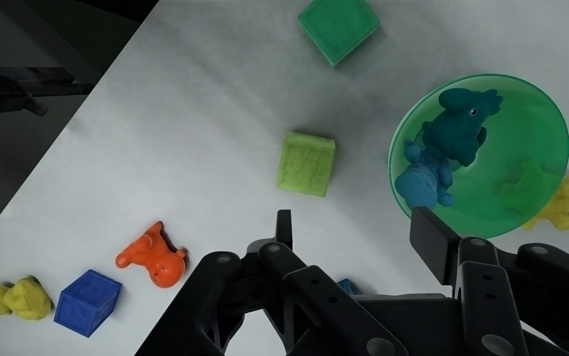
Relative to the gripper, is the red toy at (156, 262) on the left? Yes
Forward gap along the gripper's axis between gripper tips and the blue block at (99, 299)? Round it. The blue block at (99, 299) is 20 cm ahead.
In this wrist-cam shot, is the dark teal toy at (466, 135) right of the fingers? Yes
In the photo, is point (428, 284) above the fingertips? No.
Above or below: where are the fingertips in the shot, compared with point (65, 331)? The fingertips appear above point (65, 331) in the shot.
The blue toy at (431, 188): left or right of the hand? It's right for the blue toy at (431, 188).
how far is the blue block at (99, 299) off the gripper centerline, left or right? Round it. Maybe 28 cm left.
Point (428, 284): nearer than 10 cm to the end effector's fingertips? No
